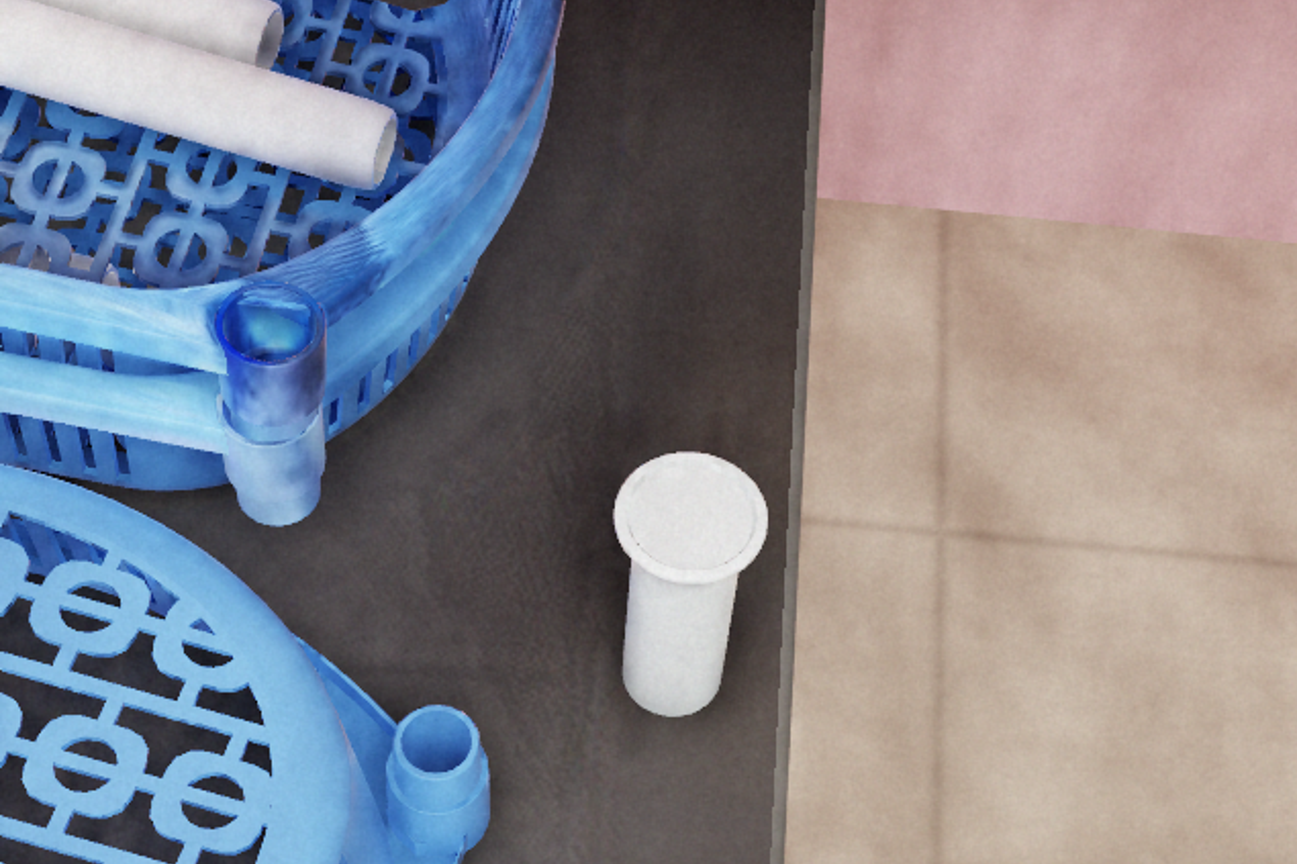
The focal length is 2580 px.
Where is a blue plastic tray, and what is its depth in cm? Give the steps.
Position in the image: (327, 785)
Edge pixels: (28, 794), (489, 794)
Size in pixels = 489 - 28 = 461 px
Real size: about 9.5 cm
Distance = focal length * real size / size in pixels = 2580 * 9.5 / 461 = 53.2 cm
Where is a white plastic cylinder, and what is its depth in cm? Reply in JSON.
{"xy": [687, 515], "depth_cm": 52.1}
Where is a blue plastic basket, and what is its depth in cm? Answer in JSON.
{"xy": [489, 45], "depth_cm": 61.9}
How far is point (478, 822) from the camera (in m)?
0.541
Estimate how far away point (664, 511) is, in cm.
52.1
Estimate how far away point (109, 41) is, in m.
0.586
